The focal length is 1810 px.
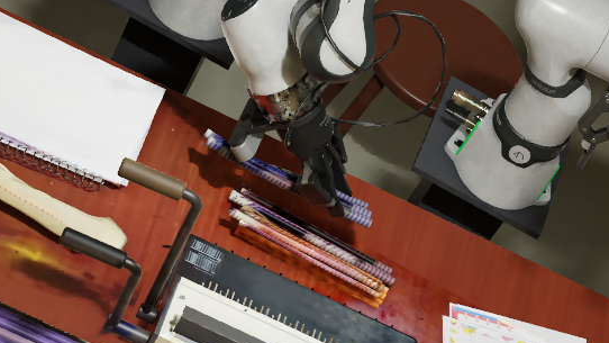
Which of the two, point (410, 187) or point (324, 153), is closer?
point (324, 153)

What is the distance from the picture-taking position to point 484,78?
135.32 inches

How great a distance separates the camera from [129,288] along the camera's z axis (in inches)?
86.21

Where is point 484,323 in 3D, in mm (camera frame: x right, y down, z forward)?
(266, 223, 2666)

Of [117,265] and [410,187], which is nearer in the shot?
[117,265]

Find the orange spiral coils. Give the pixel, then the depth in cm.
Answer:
(251,225), 255.0 cm

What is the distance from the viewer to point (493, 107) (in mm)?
2846

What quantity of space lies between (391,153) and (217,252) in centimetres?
142.3

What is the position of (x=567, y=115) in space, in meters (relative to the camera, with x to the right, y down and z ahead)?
(0.392, -0.084, 2.697)

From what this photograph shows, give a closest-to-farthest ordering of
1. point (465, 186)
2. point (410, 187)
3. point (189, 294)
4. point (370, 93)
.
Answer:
point (189, 294)
point (465, 186)
point (370, 93)
point (410, 187)

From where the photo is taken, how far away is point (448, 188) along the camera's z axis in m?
2.826

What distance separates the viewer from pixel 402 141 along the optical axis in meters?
3.925

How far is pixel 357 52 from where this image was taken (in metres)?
2.340

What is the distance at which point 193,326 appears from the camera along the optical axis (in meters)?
2.266

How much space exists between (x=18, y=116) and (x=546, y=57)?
2.504 feet

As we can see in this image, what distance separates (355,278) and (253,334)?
0.286 m

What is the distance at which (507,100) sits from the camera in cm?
276.9

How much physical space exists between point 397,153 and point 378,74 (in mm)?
556
